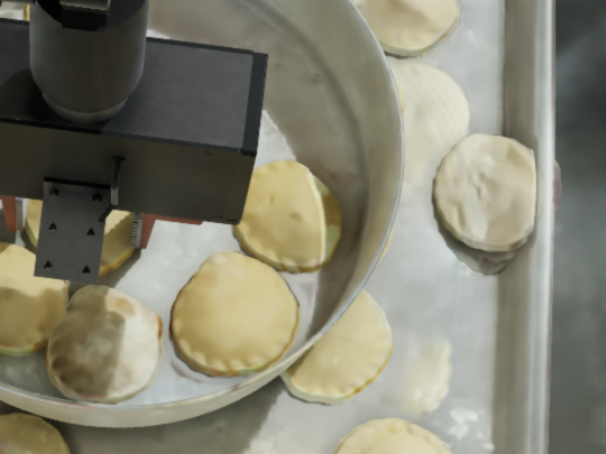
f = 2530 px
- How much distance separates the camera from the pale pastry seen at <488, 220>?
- Looks like 1170 mm.
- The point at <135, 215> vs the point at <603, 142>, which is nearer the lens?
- The point at <135, 215> is closer.
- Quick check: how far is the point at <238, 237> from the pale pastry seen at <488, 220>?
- Approximately 116 mm.
